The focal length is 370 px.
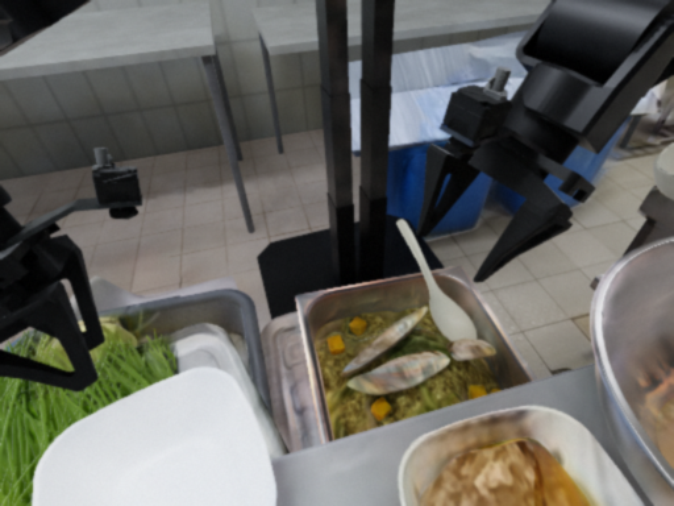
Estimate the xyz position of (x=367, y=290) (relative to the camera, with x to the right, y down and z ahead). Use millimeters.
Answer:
(45, 55, 550)

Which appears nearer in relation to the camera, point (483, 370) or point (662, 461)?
point (662, 461)

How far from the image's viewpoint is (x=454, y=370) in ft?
1.49

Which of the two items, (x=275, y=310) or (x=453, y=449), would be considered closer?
(x=453, y=449)

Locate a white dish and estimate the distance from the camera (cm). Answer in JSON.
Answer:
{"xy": [554, 439], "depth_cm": 28.0}

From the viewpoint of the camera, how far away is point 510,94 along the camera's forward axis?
4.666 feet

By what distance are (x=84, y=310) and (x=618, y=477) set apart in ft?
1.30

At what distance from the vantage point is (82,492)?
27.9 centimetres

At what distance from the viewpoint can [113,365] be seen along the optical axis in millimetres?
528

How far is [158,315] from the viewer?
618 mm

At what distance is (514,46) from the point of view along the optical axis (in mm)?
1421

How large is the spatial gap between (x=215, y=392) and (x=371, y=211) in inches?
29.90

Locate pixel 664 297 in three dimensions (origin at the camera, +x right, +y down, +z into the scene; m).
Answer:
(0.289, 0.039, 0.331)

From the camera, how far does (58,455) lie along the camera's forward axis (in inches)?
10.86

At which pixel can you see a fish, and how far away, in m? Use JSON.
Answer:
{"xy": [387, 341], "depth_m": 0.460}

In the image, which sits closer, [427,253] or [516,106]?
[516,106]

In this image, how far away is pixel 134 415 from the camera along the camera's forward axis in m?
0.31

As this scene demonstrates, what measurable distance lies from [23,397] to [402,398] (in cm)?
48.0

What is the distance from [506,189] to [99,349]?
69.57 inches
